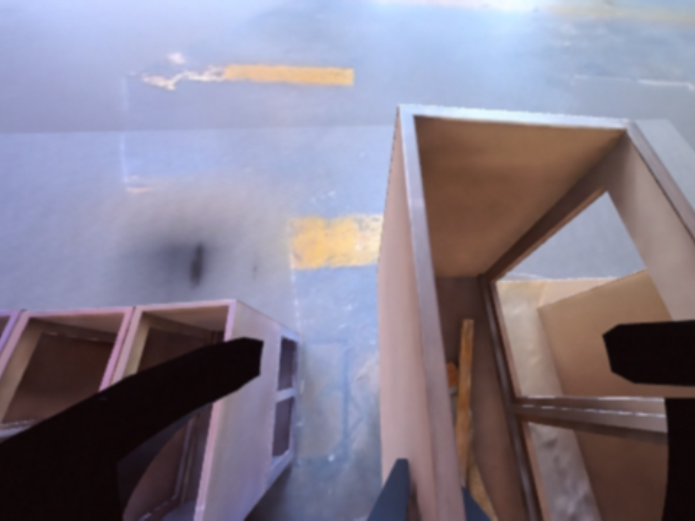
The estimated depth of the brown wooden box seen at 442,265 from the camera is 25.4 cm.
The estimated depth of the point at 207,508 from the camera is 31.0 cm.
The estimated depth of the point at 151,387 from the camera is 1.7 cm.
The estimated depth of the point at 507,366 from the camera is 22.1 cm.
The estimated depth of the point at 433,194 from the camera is 16.2 cm.
